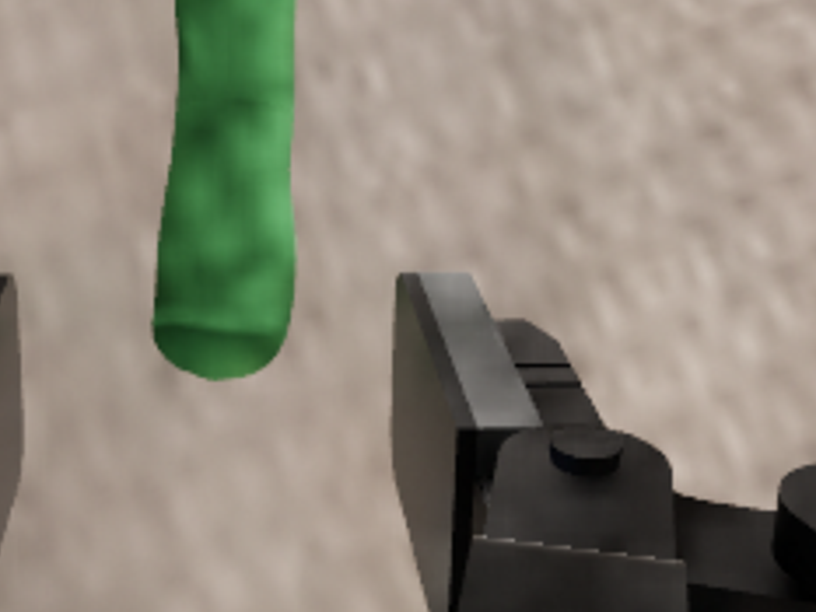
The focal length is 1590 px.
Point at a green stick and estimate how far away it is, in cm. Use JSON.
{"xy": [225, 253], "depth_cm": 15.3}
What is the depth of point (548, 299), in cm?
22.0
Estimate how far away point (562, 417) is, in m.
0.13
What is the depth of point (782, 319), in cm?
21.9
